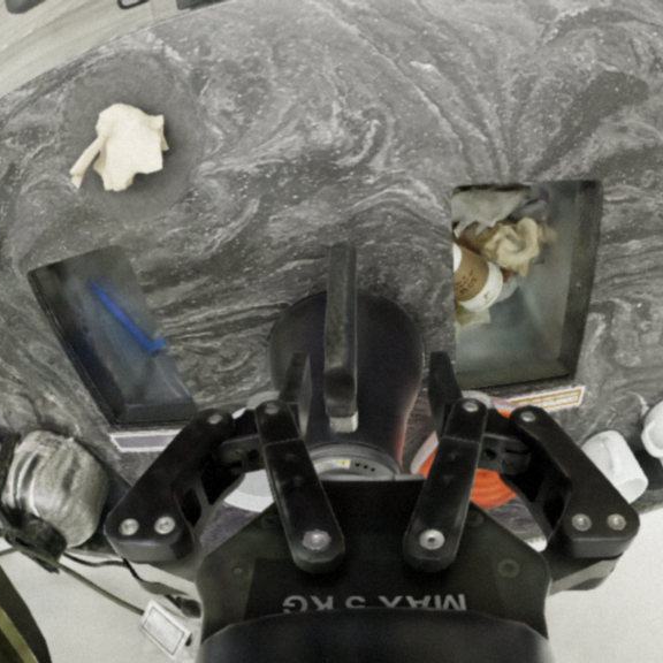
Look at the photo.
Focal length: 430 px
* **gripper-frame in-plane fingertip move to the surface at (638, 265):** Right: 27.7 cm; down: 1.3 cm.
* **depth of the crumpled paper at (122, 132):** 26.5 cm.
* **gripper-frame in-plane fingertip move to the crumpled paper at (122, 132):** Left: 18.7 cm; up: 11.2 cm.
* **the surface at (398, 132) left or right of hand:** Right.
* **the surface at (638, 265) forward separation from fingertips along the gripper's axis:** 21.1 cm.
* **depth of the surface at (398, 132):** 30.8 cm.
